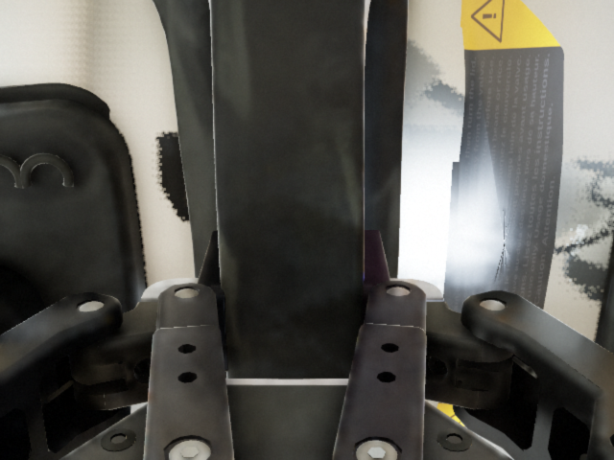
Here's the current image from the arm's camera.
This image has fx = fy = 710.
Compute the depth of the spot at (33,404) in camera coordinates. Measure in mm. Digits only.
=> 128
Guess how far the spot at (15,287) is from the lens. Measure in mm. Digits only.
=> 195
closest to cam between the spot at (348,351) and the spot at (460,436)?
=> spot at (460,436)
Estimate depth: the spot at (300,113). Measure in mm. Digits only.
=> 148
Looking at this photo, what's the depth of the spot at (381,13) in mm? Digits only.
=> 178
